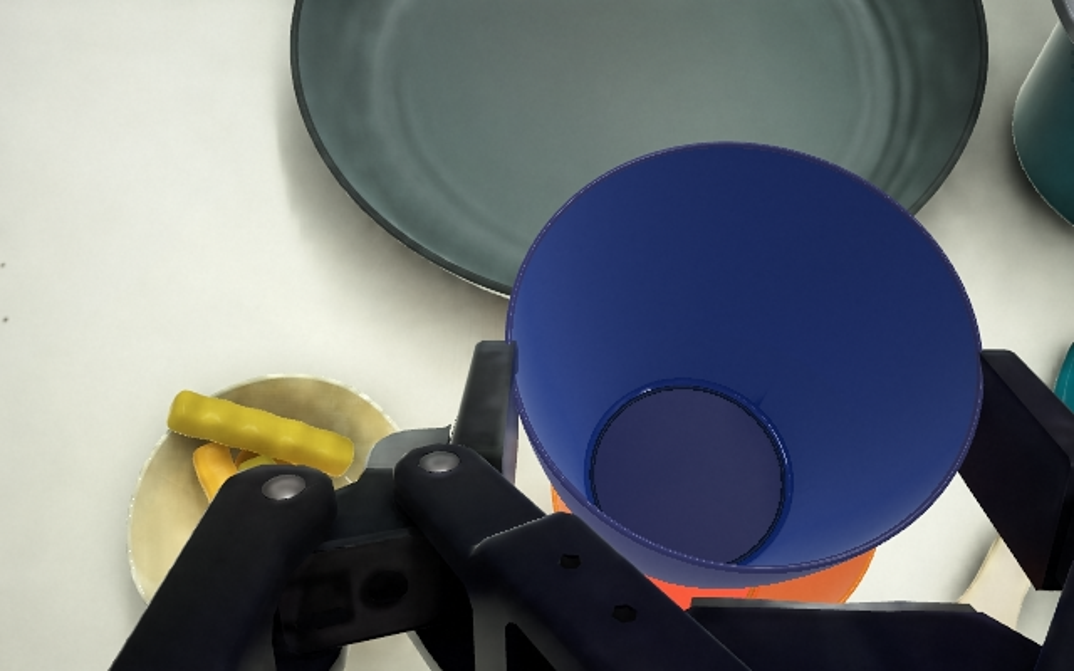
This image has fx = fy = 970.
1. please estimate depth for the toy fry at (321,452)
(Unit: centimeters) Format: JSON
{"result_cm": 29.0}
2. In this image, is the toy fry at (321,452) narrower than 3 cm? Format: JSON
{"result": true}
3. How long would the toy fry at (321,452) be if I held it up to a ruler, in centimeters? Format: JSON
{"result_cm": 5.5}
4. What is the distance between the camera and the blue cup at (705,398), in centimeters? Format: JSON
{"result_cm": 23.7}
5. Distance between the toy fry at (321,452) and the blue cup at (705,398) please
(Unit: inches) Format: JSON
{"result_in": 4.7}
